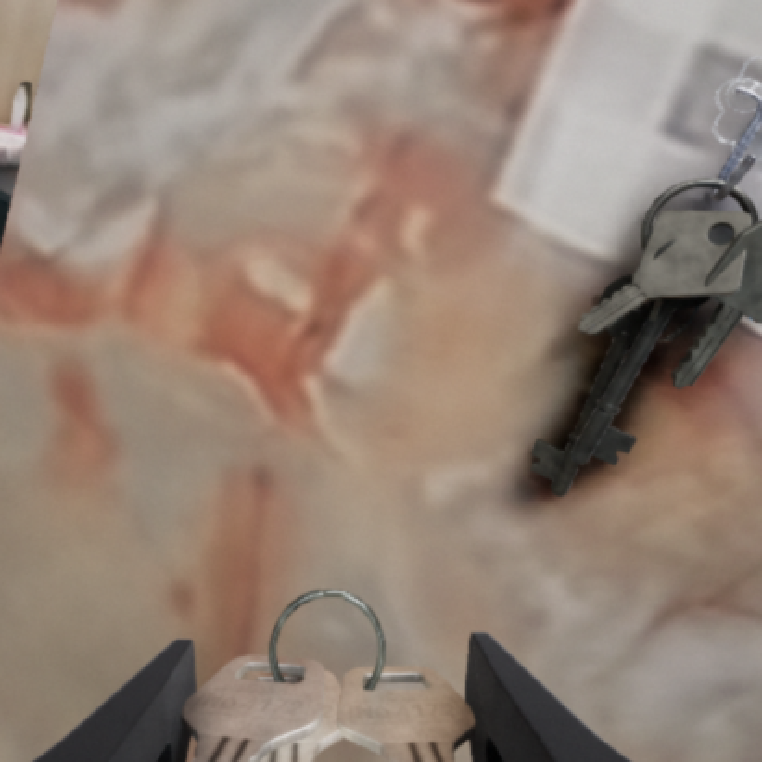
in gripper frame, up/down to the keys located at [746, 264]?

To line the gripper up with the keys located at [746, 264] in its own frame, it must move 58 millimeters up.

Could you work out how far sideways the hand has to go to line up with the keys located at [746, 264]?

Taken left-right from the claw, the keys located at [746, 264] are located 98 millimeters to the right.

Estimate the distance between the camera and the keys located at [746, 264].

From the viewpoint of this photo, the keys located at [746, 264] are 149 millimeters away.

